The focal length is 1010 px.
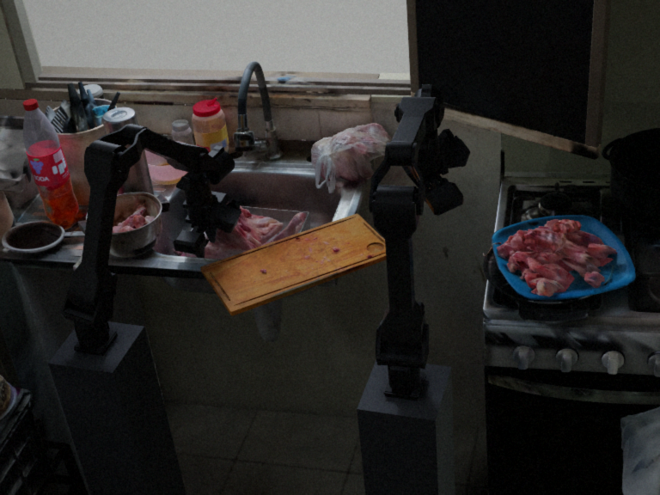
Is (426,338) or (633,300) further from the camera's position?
(633,300)

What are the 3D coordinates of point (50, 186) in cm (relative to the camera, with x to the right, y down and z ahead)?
(-63.1, -13.7, 229.0)

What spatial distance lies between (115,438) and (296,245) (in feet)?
1.80

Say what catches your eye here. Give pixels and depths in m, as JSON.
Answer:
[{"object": "wooden cutting board", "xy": [288, 270], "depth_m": 2.111}, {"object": "soda bottle", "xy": [55, 173], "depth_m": 2.277}]

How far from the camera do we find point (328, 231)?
2216 millimetres

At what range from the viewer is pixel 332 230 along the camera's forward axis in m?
2.22

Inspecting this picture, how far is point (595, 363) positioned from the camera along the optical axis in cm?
192.9

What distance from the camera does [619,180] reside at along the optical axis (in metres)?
2.06

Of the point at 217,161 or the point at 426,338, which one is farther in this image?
the point at 217,161

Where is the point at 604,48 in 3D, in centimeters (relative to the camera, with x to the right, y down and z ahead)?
(52.5, -38.1, 194.1)

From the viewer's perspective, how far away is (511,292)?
1.93 m

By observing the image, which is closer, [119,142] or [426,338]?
[426,338]

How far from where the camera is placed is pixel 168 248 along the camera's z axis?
7.884ft

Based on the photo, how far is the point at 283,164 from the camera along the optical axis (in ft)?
8.17

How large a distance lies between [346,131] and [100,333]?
0.77 metres

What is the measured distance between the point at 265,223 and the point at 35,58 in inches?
29.90

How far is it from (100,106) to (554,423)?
1.26 m

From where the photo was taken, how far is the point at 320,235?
2.21m
